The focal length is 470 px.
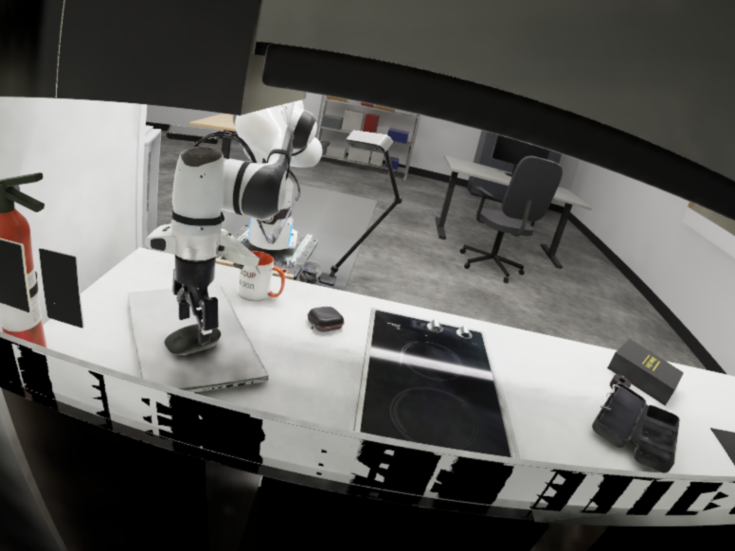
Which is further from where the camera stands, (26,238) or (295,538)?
(295,538)

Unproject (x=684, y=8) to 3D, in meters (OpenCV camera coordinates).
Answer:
(0.338, -0.287, 0.360)

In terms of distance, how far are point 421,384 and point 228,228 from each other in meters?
1.131

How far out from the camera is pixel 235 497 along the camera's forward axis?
1.036m

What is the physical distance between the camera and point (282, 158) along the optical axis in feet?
2.749

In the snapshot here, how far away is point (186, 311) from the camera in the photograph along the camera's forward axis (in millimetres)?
867

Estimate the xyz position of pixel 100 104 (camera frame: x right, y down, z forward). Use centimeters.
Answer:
(-65.0, -42.9, 96.3)

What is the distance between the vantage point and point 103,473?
74.8 cm

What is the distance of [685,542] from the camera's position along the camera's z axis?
76.0 cm

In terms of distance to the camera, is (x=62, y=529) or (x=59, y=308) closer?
(x=59, y=308)

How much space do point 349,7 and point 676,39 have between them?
13.58 inches

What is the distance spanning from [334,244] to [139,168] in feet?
2.654

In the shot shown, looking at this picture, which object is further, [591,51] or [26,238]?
[26,238]

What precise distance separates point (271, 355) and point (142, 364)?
26.3 cm

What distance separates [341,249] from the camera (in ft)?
5.852

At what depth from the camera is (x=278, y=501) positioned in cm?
81.3

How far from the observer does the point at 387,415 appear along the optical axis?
0.821 meters
